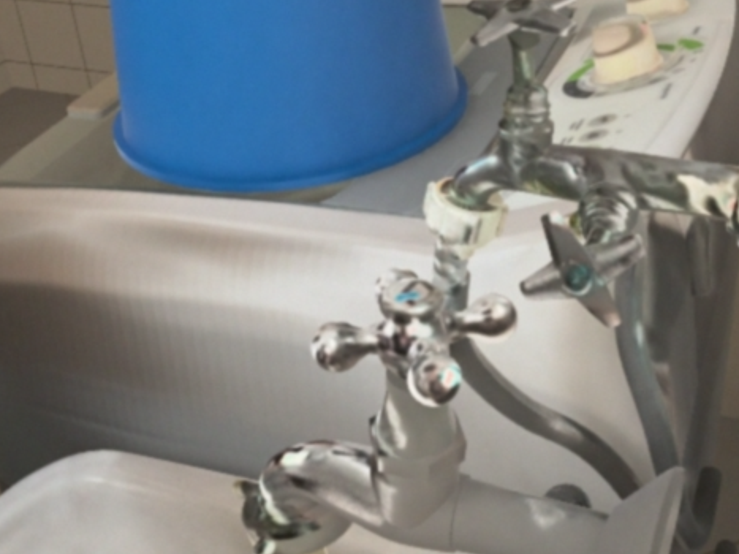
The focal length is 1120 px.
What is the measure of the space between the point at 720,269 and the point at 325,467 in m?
0.629

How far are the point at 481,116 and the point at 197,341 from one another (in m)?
0.288

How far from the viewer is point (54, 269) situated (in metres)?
0.843

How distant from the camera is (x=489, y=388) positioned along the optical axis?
1.943 feet

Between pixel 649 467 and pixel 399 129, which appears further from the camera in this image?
pixel 399 129

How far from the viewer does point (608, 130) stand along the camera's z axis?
796 mm

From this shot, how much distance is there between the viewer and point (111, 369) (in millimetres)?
857

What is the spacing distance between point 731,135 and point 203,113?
42.1 cm

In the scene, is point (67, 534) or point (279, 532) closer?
point (279, 532)

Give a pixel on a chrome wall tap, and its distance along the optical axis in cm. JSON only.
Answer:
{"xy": [317, 485], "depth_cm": 31.7}

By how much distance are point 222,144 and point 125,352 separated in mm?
171

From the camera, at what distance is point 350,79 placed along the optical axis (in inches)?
31.57

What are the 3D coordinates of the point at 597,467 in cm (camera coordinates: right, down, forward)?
(13.6, 11.4, 66.3)

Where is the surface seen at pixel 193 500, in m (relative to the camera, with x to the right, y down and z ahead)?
(-0.118, 0.150, 0.755)

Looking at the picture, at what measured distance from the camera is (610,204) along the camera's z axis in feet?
1.451

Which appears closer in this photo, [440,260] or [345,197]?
[440,260]

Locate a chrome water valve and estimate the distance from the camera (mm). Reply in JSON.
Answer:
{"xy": [706, 195], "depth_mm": 442}

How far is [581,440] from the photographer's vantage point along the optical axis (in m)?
0.642

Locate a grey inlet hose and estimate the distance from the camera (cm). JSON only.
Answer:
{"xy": [467, 350], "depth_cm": 56.4}

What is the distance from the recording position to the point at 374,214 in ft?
2.540
